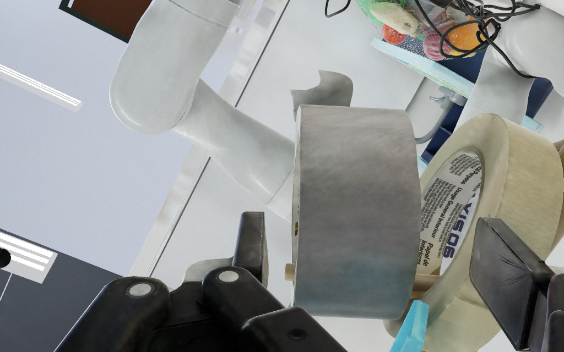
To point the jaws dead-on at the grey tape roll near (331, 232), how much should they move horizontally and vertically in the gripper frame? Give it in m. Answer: left: 0.005 meters / down: 0.019 meters
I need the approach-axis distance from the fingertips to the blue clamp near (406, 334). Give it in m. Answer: ~0.038 meters
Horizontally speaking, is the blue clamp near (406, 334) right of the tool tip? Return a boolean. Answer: true
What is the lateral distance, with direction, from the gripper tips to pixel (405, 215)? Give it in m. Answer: right: 0.024 meters
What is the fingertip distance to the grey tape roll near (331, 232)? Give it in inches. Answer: ~1.8 inches
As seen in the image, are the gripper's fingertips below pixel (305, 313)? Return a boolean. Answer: false
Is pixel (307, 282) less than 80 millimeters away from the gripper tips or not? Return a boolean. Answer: true
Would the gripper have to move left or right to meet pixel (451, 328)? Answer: right
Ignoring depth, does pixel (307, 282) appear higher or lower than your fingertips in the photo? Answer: lower
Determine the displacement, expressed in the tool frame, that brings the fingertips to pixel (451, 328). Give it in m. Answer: right: 0.043 meters / down: 0.056 meters / forward: 0.030 meters
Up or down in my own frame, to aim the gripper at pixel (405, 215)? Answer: down
